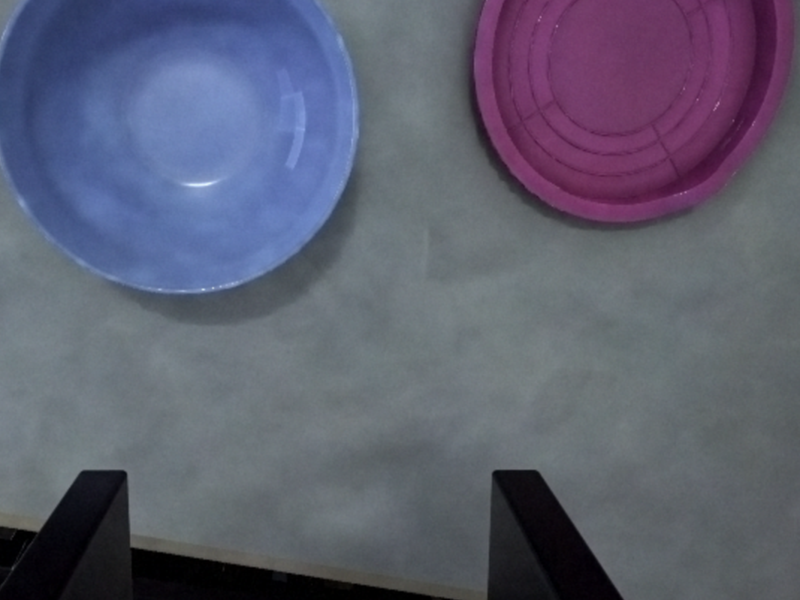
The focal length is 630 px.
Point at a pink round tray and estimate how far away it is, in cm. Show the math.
Pixel: (670, 74)
Endpoints: (474, 47), (794, 47)
Apparent span = 794 - 474 = 320 px
Real span ~ 17.7 cm
Distance = focal length * real span / apparent span = 630 * 17.7 / 320 = 34.8 cm
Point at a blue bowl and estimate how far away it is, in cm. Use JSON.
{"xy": [183, 171], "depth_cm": 33.4}
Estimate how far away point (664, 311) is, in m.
0.384
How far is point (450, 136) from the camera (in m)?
0.350
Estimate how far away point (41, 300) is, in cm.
34.5
